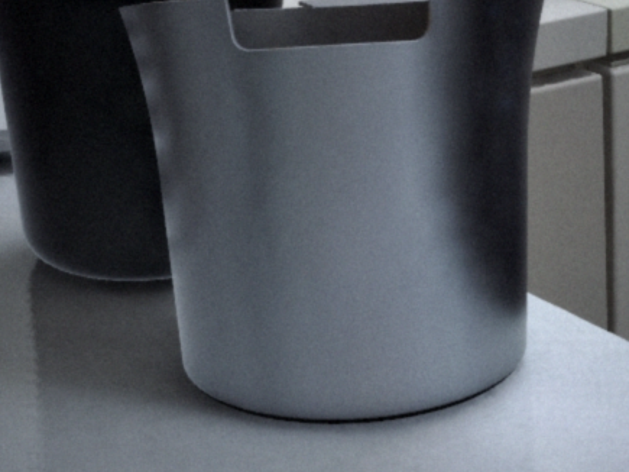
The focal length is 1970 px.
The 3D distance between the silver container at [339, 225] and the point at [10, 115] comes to 252 mm.
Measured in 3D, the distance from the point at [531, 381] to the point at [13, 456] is 209 mm.
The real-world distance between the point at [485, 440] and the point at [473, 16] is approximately 161 mm.
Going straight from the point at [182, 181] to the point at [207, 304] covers 50 mm.
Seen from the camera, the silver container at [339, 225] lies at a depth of 738 mm.
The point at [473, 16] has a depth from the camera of 722 mm.
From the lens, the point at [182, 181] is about 766 mm away.
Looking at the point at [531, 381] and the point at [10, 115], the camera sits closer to the point at [531, 381].
